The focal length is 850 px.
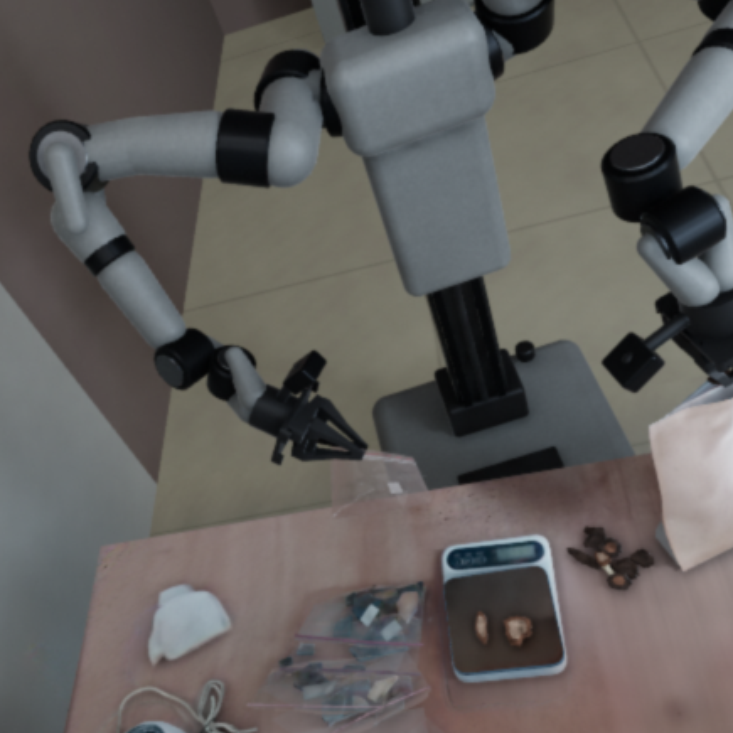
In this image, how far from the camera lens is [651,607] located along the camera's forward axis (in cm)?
100.8

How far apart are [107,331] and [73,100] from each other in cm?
61.4

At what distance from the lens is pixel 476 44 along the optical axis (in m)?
1.018

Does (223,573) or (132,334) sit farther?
(132,334)

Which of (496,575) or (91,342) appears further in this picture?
(91,342)

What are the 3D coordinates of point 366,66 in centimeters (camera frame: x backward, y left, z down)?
(-101.6, 0.1, -35.6)

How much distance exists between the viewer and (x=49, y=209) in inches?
74.83

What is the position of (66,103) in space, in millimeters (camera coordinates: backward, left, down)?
(-2105, 755, -661)

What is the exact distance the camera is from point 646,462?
3.734 ft

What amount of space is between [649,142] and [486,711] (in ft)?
2.090

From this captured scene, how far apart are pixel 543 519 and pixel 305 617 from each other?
337 millimetres

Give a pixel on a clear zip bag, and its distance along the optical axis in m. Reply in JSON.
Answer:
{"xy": [398, 482], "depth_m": 1.093}

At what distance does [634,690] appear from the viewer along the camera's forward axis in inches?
37.43

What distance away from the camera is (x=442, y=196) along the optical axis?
1191 millimetres

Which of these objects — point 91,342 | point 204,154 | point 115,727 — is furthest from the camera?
point 91,342

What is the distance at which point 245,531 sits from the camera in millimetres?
1232

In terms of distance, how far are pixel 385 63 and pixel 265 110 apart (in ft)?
0.502

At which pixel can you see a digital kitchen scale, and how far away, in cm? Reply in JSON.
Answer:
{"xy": [526, 572], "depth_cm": 104.4}

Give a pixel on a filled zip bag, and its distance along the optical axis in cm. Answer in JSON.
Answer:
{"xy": [299, 723], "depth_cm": 99.2}

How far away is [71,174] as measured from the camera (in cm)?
99.3
